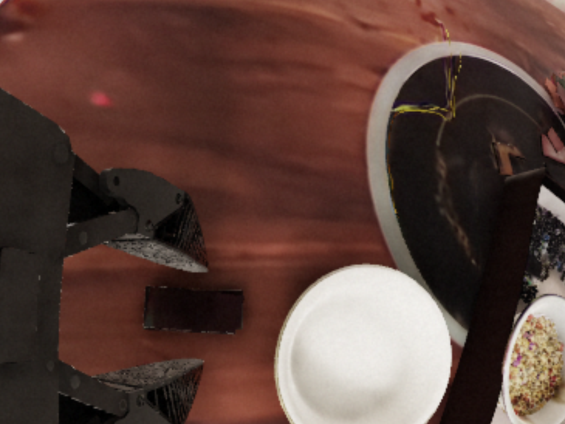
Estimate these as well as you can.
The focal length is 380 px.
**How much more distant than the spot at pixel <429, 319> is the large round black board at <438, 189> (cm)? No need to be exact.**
approx. 7cm

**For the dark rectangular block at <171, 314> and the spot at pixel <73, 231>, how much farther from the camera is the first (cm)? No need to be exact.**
approx. 11cm

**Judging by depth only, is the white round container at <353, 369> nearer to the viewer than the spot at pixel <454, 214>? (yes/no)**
yes

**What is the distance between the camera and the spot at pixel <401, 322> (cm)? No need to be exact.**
approx. 23cm

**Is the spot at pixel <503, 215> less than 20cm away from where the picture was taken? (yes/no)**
no

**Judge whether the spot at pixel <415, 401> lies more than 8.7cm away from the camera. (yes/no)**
yes

